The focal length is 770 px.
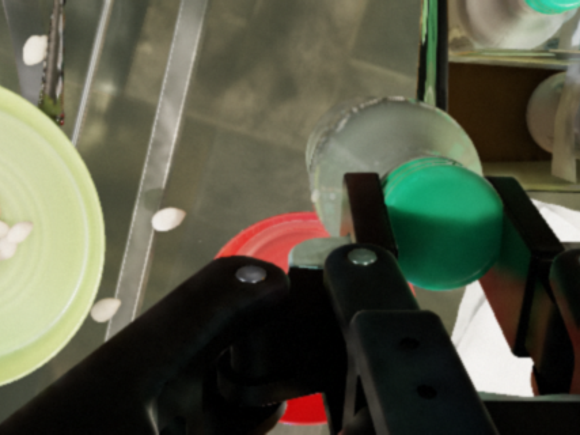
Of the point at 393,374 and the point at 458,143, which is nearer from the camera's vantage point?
the point at 393,374

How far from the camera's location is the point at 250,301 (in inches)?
4.42

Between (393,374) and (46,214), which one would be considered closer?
(393,374)

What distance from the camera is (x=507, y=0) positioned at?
1.004 ft

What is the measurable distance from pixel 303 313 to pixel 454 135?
0.332 feet

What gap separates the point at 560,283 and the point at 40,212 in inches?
14.99

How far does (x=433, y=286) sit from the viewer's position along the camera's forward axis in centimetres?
15.1

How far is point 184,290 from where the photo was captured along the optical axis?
11.3cm

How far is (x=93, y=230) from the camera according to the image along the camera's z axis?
1.471ft

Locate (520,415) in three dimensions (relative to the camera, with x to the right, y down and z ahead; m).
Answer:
(0.028, 0.024, 0.094)

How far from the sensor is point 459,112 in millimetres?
439

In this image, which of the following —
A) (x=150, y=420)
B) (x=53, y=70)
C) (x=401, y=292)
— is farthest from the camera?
(x=53, y=70)

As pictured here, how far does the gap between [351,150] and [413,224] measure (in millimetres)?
56

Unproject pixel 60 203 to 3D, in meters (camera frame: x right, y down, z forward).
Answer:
(-0.135, -0.008, 0.449)

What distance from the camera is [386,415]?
0.084 m

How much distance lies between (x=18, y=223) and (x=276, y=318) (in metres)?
0.368

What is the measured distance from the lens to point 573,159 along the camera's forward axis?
34.1 cm

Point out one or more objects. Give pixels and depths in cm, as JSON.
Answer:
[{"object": "silver spoon", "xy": [55, 89], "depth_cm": 43.8}, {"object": "green plate", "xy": [12, 313], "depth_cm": 46.1}]
